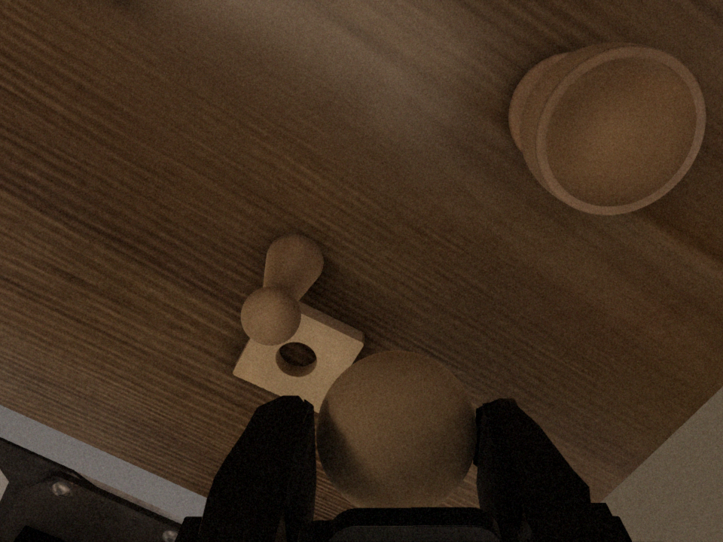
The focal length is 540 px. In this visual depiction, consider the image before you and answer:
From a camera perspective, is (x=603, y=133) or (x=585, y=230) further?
(x=585, y=230)

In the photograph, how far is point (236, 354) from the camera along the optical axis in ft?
0.832

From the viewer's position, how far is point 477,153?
212mm

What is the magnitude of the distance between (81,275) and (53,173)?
4.5 centimetres

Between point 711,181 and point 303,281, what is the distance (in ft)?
0.544

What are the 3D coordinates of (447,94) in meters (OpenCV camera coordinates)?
(0.033, -0.067, 0.204)

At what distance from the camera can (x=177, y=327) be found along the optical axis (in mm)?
250

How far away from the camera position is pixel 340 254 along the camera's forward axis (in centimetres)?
23.1

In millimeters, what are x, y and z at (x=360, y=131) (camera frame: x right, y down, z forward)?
(0, -54, 211)

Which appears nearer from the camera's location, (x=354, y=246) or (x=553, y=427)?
(x=354, y=246)

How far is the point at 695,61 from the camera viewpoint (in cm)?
19.5

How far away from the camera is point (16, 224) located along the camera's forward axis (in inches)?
9.20

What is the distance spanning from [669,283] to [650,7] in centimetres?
11.1

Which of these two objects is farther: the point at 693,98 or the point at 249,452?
the point at 693,98

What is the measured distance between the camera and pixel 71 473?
302 millimetres

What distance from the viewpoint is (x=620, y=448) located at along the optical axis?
0.867 feet

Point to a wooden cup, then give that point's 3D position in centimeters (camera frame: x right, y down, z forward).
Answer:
(650, 114), at (9.1, -4.9, 16.8)

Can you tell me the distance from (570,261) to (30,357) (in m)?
0.249
